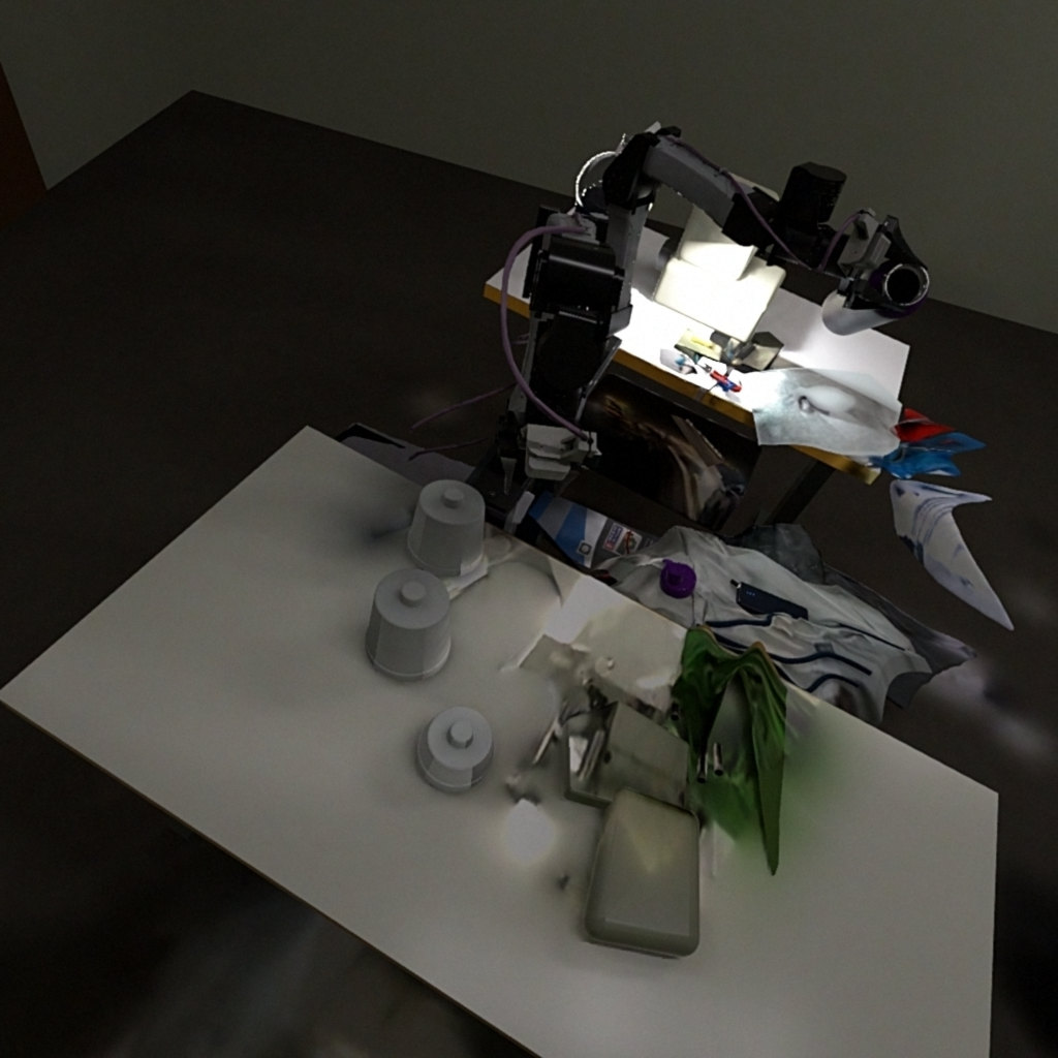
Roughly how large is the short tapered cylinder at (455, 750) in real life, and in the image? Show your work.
Physical size ≈ 10.8 cm
Opposite edges: (455, 706), (455, 791)
Apparent size = 791 − 706 = 85 px
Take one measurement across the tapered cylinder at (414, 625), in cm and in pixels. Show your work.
Physical size ≈ 11.1 cm
Opposite edges: (369, 625), (449, 625)
Apparent size = 449 − 369 = 80 px
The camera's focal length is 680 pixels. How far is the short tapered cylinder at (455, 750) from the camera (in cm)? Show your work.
Distance = focal length × physical size ÷ apparent size = 680 × 10.8 ÷ 85 = 86.4 cm
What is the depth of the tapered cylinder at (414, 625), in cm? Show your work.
Distance = focal length × physical size ÷ apparent size = 680 × 11.1 ÷ 80 = 94.3 cm
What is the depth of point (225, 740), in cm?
89.6
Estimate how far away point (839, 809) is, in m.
0.996
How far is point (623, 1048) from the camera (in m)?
0.775
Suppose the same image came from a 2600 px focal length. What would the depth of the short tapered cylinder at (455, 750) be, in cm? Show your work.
Distance = focal length × physical size ÷ apparent size = 2600 × 10.8 ÷ 85 = 330.4 cm
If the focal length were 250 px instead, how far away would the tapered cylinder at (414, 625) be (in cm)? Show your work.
Distance = focal length × physical size ÷ apparent size = 250 × 11.1 ÷ 80 = 34.7 cm
